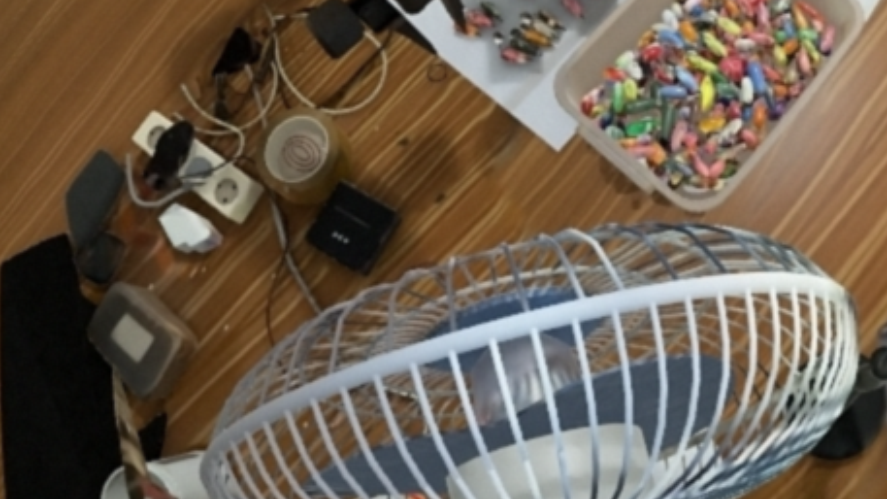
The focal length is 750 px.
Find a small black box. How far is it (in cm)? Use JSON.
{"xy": [363, 232], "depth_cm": 83.2}
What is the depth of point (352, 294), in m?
0.838
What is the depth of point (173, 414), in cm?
85.9
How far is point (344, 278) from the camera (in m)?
0.847
